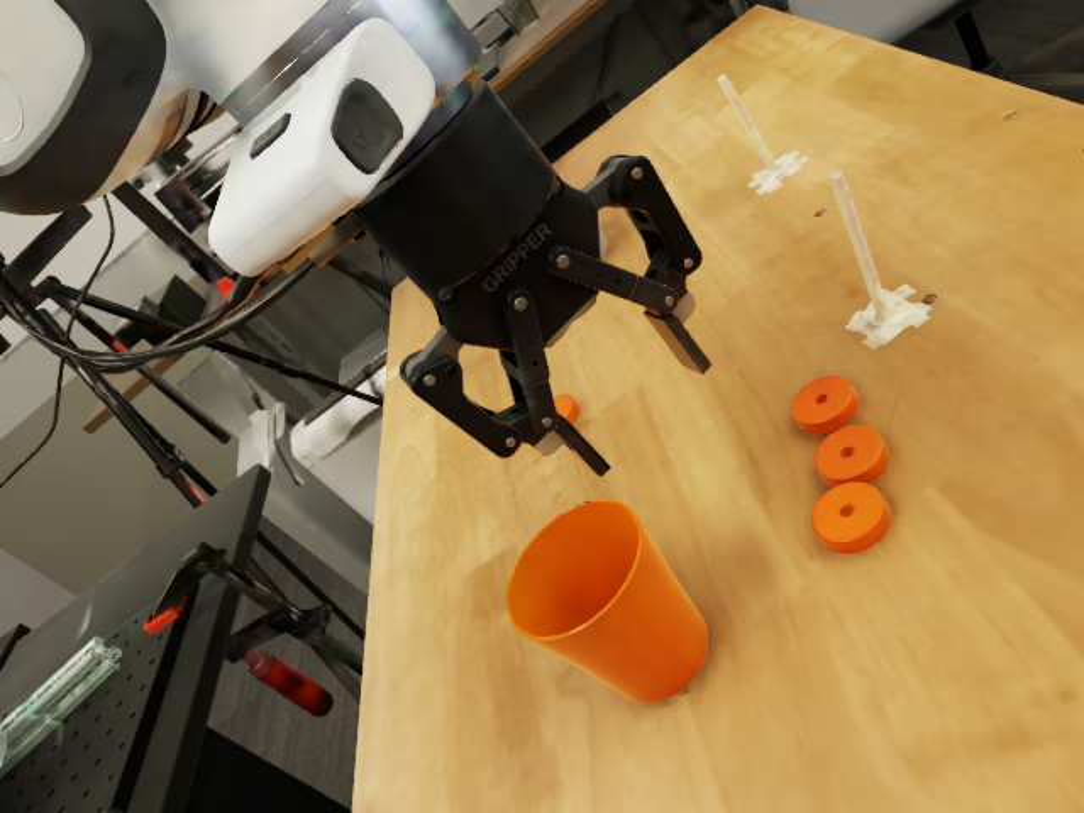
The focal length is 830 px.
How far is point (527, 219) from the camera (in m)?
0.317
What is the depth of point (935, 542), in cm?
38.0
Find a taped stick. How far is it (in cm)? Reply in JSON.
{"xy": [890, 324], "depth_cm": 49.3}
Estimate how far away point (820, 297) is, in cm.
55.6
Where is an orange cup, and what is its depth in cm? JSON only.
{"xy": [624, 595], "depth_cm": 36.2}
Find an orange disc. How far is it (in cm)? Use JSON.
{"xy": [835, 409], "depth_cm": 46.1}
